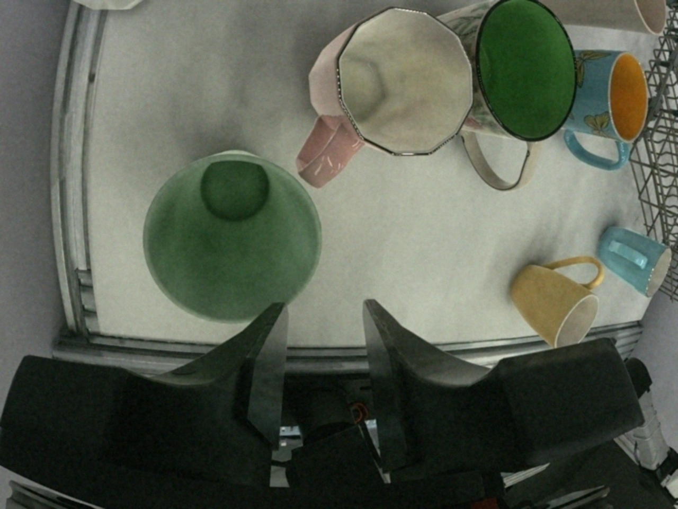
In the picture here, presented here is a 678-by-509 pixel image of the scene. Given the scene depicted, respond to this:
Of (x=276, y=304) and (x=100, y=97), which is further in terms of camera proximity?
(x=100, y=97)

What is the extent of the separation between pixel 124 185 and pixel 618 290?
80.5cm

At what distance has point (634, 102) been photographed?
8.96 inches

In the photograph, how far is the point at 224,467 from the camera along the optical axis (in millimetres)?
61

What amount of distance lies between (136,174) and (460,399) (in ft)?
0.919

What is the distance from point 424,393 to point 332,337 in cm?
30.4

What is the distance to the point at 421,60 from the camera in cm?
20.1

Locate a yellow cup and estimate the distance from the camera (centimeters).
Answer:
(556, 308), 32.5 centimeters

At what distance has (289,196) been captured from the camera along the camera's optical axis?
0.666 feet

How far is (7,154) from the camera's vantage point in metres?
0.177

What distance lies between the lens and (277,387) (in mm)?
116

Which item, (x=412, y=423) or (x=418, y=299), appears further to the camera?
(x=418, y=299)

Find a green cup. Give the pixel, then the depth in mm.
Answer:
(222, 204), 269 mm

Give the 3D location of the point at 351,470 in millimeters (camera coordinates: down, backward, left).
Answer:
(180, -250, -10)

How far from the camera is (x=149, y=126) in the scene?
22.9cm

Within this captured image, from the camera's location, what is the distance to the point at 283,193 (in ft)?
0.726

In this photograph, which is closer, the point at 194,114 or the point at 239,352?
the point at 239,352

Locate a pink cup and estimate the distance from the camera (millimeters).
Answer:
(417, 58), 204 millimeters

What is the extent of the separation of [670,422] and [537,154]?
0.961m

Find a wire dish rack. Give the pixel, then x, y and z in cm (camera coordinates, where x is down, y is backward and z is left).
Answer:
(671, 64), at (-25.2, -25.1, -44.2)

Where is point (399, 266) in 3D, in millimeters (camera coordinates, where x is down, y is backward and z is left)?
(12, -346, -62)
